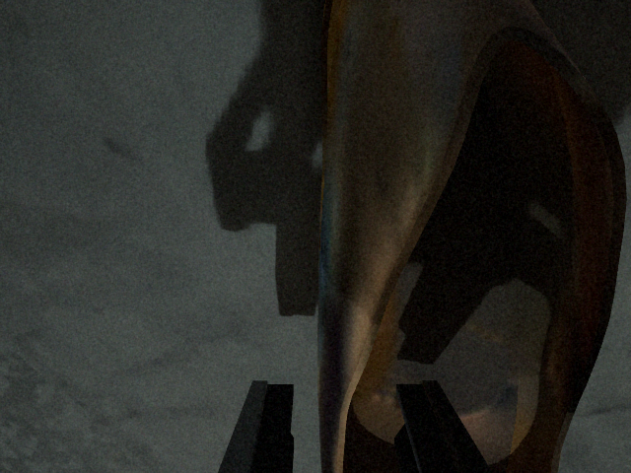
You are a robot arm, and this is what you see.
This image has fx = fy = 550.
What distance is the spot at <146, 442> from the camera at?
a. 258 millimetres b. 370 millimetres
a. 258 millimetres
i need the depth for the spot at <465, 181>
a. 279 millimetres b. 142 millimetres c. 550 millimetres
b. 142 millimetres
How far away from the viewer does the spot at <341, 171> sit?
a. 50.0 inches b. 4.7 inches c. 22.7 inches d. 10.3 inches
b. 4.7 inches
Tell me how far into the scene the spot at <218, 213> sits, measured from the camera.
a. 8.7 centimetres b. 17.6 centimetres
b. 17.6 centimetres
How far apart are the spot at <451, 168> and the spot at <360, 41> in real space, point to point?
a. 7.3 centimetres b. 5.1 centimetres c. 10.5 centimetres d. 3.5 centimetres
d. 3.5 centimetres
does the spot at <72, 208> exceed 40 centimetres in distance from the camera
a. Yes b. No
b. No
